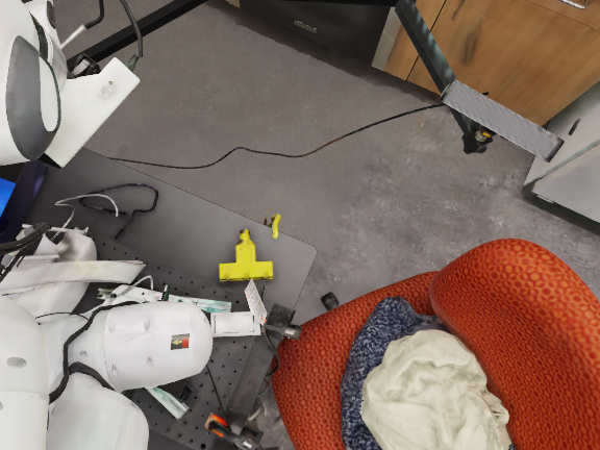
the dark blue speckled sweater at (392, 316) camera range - 4.2 ft
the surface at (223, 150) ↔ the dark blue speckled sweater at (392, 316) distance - 3.1 ft
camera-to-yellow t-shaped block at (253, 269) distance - 3.5 ft
